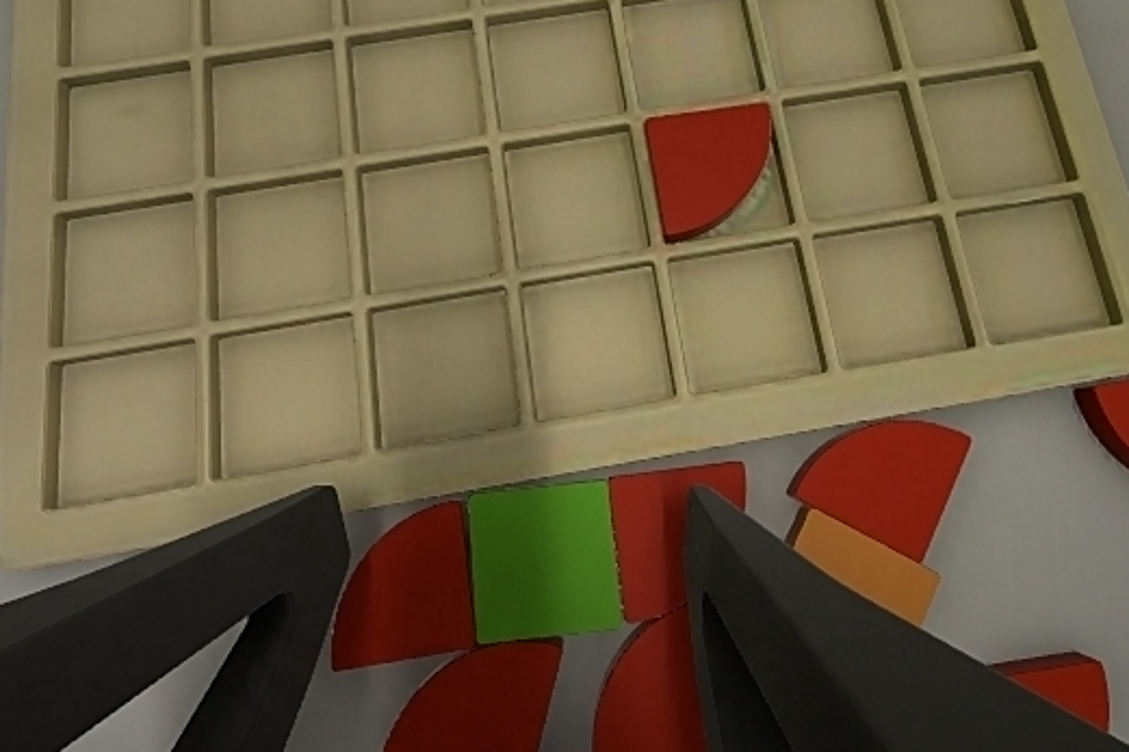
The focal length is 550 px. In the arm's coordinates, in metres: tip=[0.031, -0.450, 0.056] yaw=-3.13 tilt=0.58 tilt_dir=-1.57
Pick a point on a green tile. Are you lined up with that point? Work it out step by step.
Green tile: at (557, 553)
Going straight down, the gripper lands at: (526, 512)
Gap right in the image ≈ 0.006 m
Gap up in the image ≈ -0.007 m
Image right, in the arm's axes = (cos(yaw), sin(yaw)) = (cos(-3.13), sin(-3.13)) = (-1.000, -0.012)
Image up, in the arm's axes = (-sin(yaw), cos(yaw)) = (0.012, -1.000)
Move = gap right × image right + gap up × image up = 0.006 × (-1.000, -0.012) + (-0.007) × (0.012, -1.000) = (-0.006, 0.007) m
Goal = tip + move = (0.031, -0.450) + (-0.006, 0.007) = (0.025, -0.443) m
Distance to move = √((-0.006)² + 0.007²) = 0.009 m
Lined up (within 0.02 m)? 0.009 < 0.02, so yes
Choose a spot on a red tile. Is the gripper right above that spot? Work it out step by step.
Red tile: at (421, 564)
Going straight down, the gripper lands at: (526, 512)
Gap right in the image ≈ -0.018 m
Gap up in the image ≈ -0.009 m
Image right, in the arm's axes = (cos(yaw), sin(yaw)) = (cos(-3.13), sin(-3.13)) = (-1.000, -0.012)
Image up, in the arm's axes = (-sin(yaw), cos(yaw)) = (0.012, -1.000)
Move = gap right × image right + gap up × image up = -0.018 × (-1.000, -0.012) + (-0.009) × (0.012, -1.000) = (0.018, 0.009) m
Goal = tip + move = (0.031, -0.450) + (0.018, 0.009) = (0.049, -0.441) m
Distance to move = √(0.018² + 0.009²) = 0.02012 m
Lined up (within 0.02 m)? 0.02012 ≥ 0.02, so no
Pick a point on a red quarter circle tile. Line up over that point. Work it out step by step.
Red quarter circle tile: at (883, 501)
Going straight down, the gripper lands at: (526, 512)
Gap right in the image ≈ 0.063 m
Gap up in the image ≈ 0.001 m
Image right, in the arm's axes = (cos(yaw), sin(yaw)) = (cos(-3.13), sin(-3.13)) = (-1.000, -0.012)
Image up, in the arm's axes = (-sin(yaw), cos(yaw)) = (0.012, -1.000)
Move = gap right × image right + gap up × image up = 0.063 × (-1.000, -0.012) + 0.001 × (0.012, -1.000) = (-0.063, -0.002) m
Goal = tip + move = (0.031, -0.450) + (-0.063, -0.002) = (-0.032, -0.452) m
Distance to move = √((-0.063)² + (-0.002)²) = 0.063 m
Lined up before moving (within 0.02 m)? 0.063 ≥ 0.02, so no
